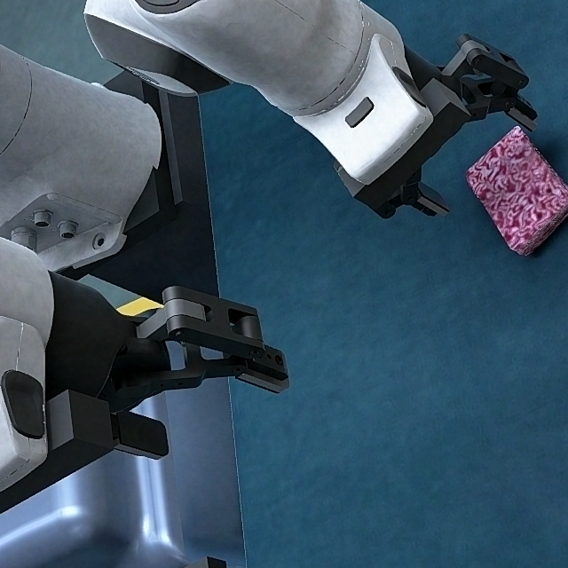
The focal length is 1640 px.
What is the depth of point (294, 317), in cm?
135.1
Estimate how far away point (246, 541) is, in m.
1.305
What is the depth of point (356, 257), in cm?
133.1
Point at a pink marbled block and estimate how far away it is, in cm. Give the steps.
Position in the image: (524, 180)
Edges: (489, 213), (549, 168)
Apparent span = √((549 − 489)² + (213 − 168)²) = 75 px
Actual span ≈ 5.8 cm
Depth = focal length × actual span / apparent span = 1640 × 5.8 / 75 = 126.8 cm
